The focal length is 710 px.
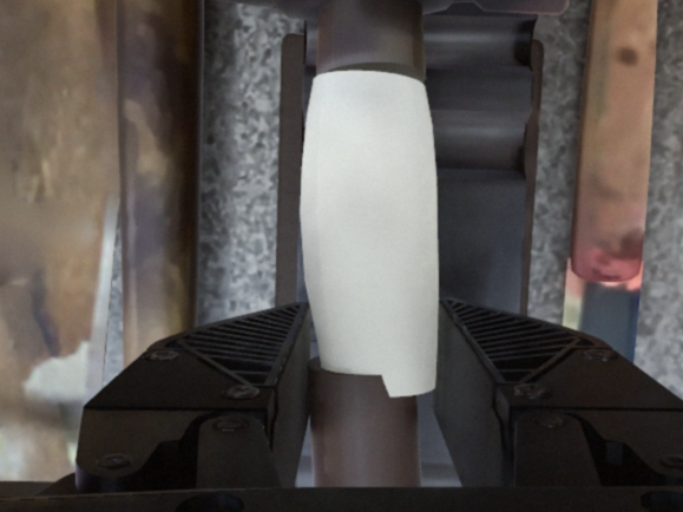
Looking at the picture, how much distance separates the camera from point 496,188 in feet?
0.582

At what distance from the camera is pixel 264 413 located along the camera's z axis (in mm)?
91

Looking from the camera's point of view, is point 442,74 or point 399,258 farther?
point 442,74

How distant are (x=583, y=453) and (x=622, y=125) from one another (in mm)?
226

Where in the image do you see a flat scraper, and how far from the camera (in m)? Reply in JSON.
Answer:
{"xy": [597, 261], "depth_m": 0.280}

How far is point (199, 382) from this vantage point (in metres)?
0.102

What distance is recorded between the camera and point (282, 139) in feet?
0.942

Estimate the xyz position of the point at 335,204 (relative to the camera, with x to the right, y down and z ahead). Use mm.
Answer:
(-1, -10, 137)

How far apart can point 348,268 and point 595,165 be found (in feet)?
0.572

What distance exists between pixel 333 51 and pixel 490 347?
0.212 ft

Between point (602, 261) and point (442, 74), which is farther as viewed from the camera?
point (602, 261)

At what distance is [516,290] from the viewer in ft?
0.590

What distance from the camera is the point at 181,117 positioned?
0.267 metres

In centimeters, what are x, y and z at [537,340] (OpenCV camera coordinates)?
(3.5, 1.5, 12.7)

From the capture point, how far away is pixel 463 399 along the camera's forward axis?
125 millimetres

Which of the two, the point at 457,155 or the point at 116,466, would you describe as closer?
the point at 116,466

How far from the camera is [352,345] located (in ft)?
0.458

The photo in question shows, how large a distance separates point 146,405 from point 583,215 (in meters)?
0.226
